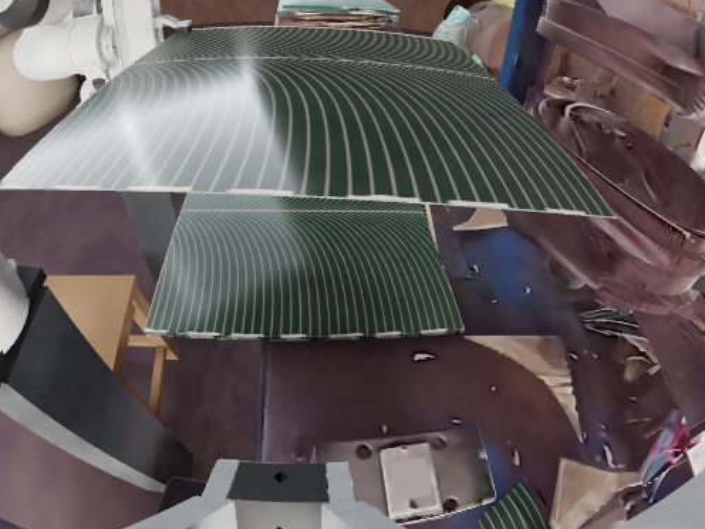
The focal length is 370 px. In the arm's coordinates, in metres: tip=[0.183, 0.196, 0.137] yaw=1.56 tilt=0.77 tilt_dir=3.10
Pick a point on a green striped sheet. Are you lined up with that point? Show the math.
Green striped sheet: pixel (174, 134)
Spot straight below the gripper: (287, 501)
Error right in the image ≈ -0.073 m
Error up in the image ≈ 0.173 m
Image right, in the arm's axes = (cos(yaw), sin(yaw)) = (cos(1.56), sin(1.56)) = (0.011, 1.000)
Image up, in the arm's axes = (-sin(yaw), cos(yaw)) = (-1.000, 0.011)
Move = error right × image right + error up × image up = -0.073 × (0.011, 1.000) + 0.173 × (-1.000, 0.011) = (-0.174, -0.071) m
Goal = tip + move = (0.183, 0.196) + (-0.174, -0.071) = (0.009, 0.125) m
Distance to move = √((-0.174)² + (-0.071)²) = 0.188 m
Lined up (within 0.02 m)? 0.188 ≥ 0.02, so no
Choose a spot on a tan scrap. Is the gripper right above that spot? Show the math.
Tan scrap: pixel (532, 354)
Spot straight below the gripper: (287, 501)
Error right in the image ≈ 0.283 m
Error up in the image ≈ 0.153 m
Image right, in the arm's axes = (cos(yaw), sin(yaw)) = (cos(1.56), sin(1.56)) = (0.011, 1.000)
Image up, in the arm's axes = (-sin(yaw), cos(yaw)) = (-1.000, 0.011)
Move = error right × image right + error up × image up = 0.283 × (0.011, 1.000) + 0.153 × (-1.000, 0.011) = (-0.150, 0.285) m
Goal = tip + move = (0.183, 0.196) + (-0.150, 0.285) = (0.033, 0.481) m
Distance to move = √((-0.150)² + 0.285²) = 0.322 m
Lined up (within 0.02 m)? 0.322 ≥ 0.02, so no
